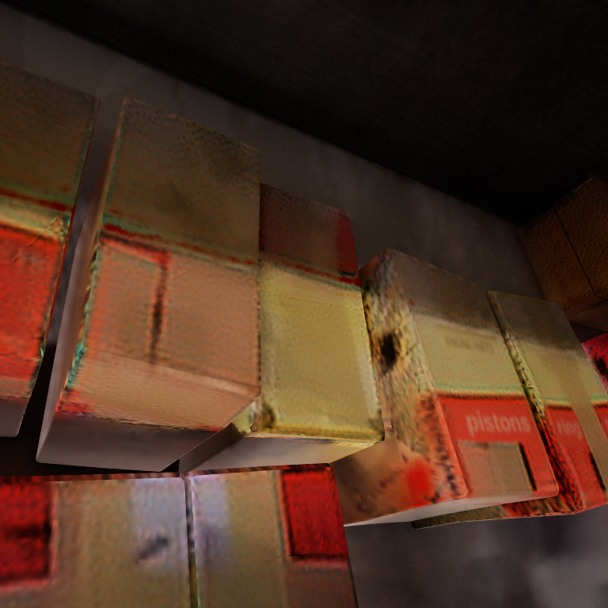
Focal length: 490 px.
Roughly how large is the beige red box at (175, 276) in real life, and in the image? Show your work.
True size ≈ 14.9 cm
Endpoints: (140, 470), (203, 126)
Apparent size = sqrt((203 - 140)^2 + (470 - 126)^2) = 350 px
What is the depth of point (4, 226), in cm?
15.8
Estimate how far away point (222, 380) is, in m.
0.15
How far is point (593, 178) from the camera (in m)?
0.50
